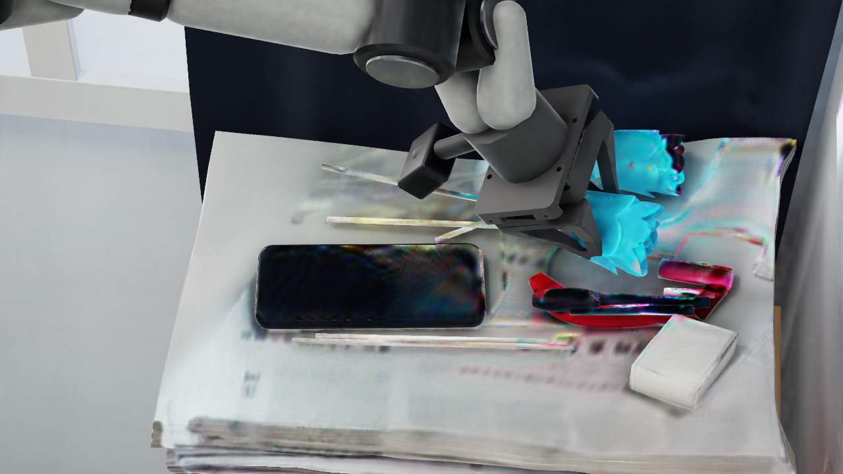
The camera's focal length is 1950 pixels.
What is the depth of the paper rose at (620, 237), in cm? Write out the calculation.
Actual span ≈ 5.9 cm
Edges: (616, 274), (625, 194)
Apparent span = sqrt((625 - 616)^2 + (274 - 194)^2) = 81 px
Depth = focal length * actual span / apparent span = 1950 * 5.9 / 81 = 142.0 cm
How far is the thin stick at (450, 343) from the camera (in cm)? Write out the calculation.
Actual span ≈ 19.6 cm
Edges: (291, 340), (574, 347)
Apparent span = sqrt((574 - 291)^2 + (347 - 340)^2) = 283 px
Depth = focal length * actual span / apparent span = 1950 * 19.6 / 283 = 135.1 cm
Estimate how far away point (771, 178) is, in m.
1.447
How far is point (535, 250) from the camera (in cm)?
141.7
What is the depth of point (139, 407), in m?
2.033
